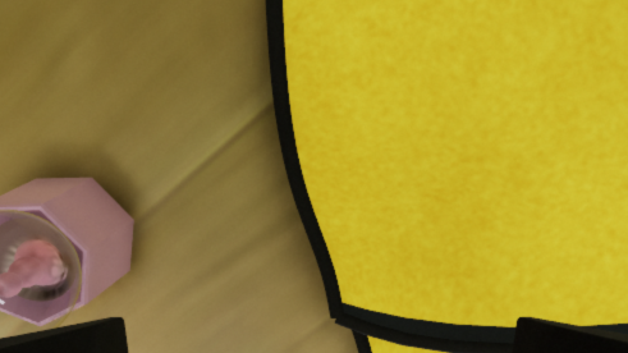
[request] Guess how far the pink snow globe located at column 14, row 252 is from the lens.
A. 15 centimeters
B. 10 centimeters
[reply] A. 15 centimeters
[request] In image space from the wrist cam, does the gripper go up or down toward the pink snow globe located at column 14, row 252?
A. down
B. up
[reply] B. up
[request] Are the gripper fingertips closer than 22 centimeters to the surface at column 62, row 219?
A. Yes
B. No
[reply] A. Yes
[request] How much further along its pointing direction must the tool tip go to reach the level of the surface at column 457, row 59?
A. 3 centimeters
B. 2 centimeters
C. 7 centimeters
[reply] C. 7 centimeters
[request] Robot self-check: advance 3.7 centimeters in gripper direction; still short of the surface at column 409, row 58?
A. No
B. Yes
[reply] B. Yes
[request] How far laterally do the gripper fingers have to travel to be aligned with the pink snow globe located at column 14, row 252?
A. left by 9 centimeters
B. right by 9 centimeters
[reply] A. left by 9 centimeters
[request] Work out how much the end effector should move sideways and vertically to point at the surface at column 409, row 58.
A. left by 3 centimeters, then up by 6 centimeters
B. right by 3 centimeters, then up by 6 centimeters
C. left by 3 centimeters, then down by 6 centimeters
D. right by 3 centimeters, then down by 6 centimeters
[reply] B. right by 3 centimeters, then up by 6 centimeters
